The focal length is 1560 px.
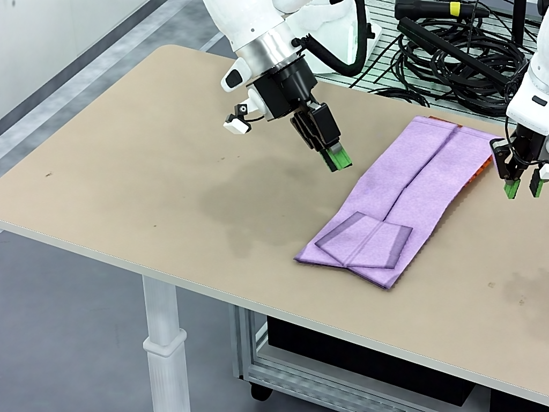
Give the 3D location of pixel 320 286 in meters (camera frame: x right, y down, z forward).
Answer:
(0.068, 0.118, 2.293)

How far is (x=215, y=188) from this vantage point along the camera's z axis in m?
2.514

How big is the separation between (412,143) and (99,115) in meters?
0.555

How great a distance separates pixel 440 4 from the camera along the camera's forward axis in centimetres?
313.3

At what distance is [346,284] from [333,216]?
0.562ft

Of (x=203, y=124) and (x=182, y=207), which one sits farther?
(x=203, y=124)

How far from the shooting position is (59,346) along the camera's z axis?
11.858ft

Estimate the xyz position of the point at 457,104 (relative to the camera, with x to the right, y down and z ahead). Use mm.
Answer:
(344, -191, 2935)

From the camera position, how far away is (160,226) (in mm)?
2433

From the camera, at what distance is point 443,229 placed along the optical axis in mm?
2397

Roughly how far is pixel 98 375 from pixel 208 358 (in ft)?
0.825

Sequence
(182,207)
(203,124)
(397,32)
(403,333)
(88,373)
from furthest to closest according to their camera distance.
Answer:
(88,373), (397,32), (203,124), (182,207), (403,333)

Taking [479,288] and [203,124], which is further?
[203,124]

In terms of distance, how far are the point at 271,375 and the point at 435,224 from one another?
3.316 ft

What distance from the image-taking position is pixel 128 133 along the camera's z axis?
2659 mm

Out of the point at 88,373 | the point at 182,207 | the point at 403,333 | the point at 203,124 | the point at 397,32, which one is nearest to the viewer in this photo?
the point at 403,333

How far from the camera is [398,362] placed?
3.203 m

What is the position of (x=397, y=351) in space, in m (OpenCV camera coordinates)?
(0.171, 0.202, 2.178)

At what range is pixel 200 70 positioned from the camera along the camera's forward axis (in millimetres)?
2826

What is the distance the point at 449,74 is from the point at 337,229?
65.6cm

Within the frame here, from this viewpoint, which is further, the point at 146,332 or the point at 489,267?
the point at 146,332

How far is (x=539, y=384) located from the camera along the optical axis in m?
2.101

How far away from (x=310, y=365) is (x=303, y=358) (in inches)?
1.02
